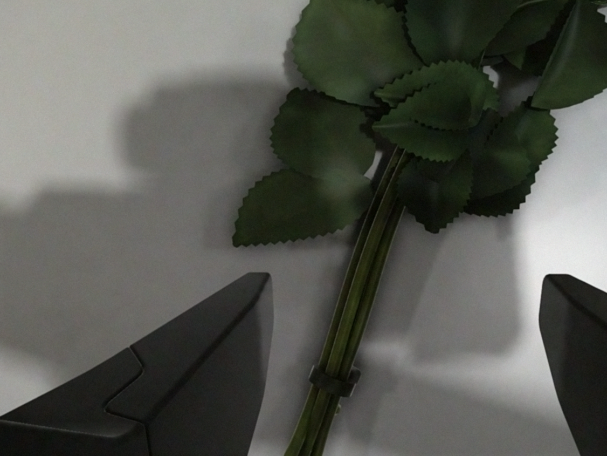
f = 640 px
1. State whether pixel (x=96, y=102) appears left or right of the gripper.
left
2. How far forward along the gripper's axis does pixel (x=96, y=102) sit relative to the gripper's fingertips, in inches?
6.6
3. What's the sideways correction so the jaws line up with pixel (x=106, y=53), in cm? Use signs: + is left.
11.8
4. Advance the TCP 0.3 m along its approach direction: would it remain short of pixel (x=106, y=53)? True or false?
False.
